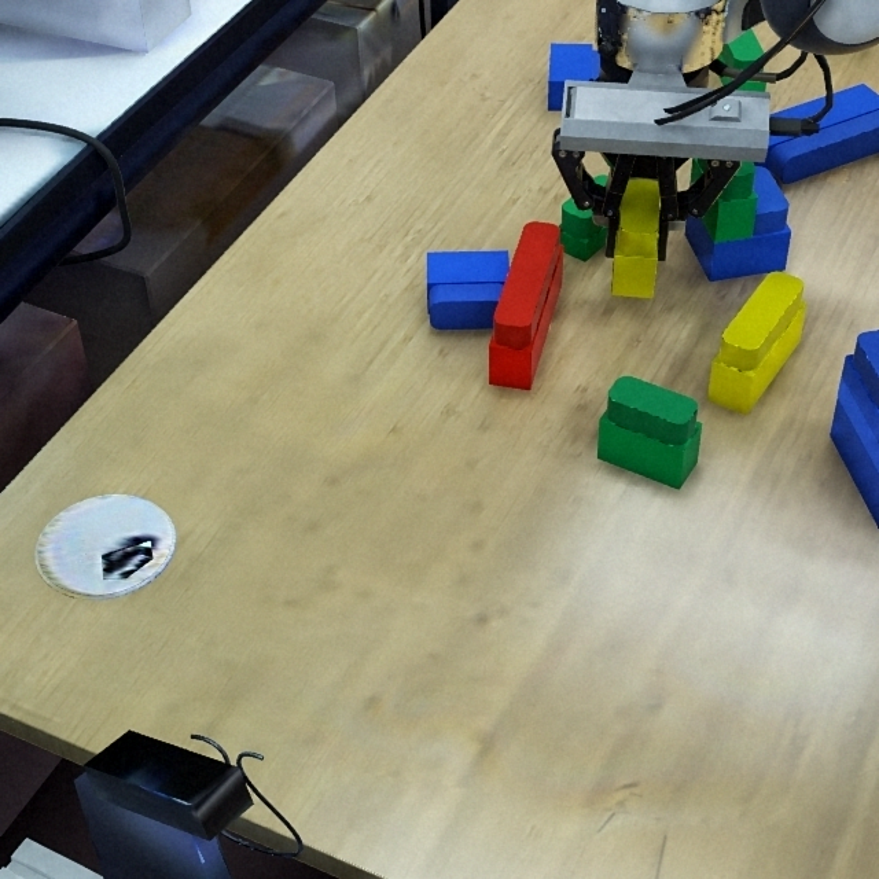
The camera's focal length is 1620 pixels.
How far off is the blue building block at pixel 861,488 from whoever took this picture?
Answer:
It's roughly 43.4 inches from the lens.
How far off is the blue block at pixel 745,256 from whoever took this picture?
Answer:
Roughly 49.7 inches from the viewpoint.
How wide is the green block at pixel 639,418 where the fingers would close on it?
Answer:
2.8 inches or so.
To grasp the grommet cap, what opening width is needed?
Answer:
The grommet cap: about 3.5 inches.
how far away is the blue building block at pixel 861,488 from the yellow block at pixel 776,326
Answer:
That's roughly 5.2 inches.
